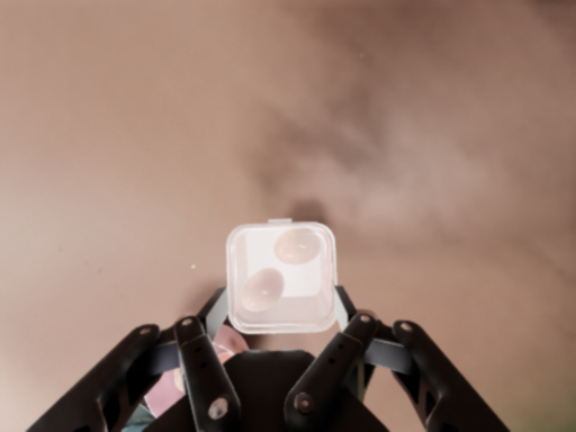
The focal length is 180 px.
Can you see whether the point at x=511, y=221 or the egg box lid at x=276, y=266 is farther from the camera? Answer: point at x=511, y=221
I'd like the distance from the camera to the point at x=128, y=186. (Unit: millimeters) Leave out the unit. Answer: 218
How far is the point at x=132, y=170 from me, looking through this camera? (Unit: millimeters) Leave out the unit. Answer: 216
What's the range from the camera to the point at x=440, y=93? (Unit: millimeters) Leave out the unit. Answer: 203
How far from the egg box lid at x=276, y=266 is the point at x=132, y=170? (Unit: millimeters) Leave out the unit. Answer: 214
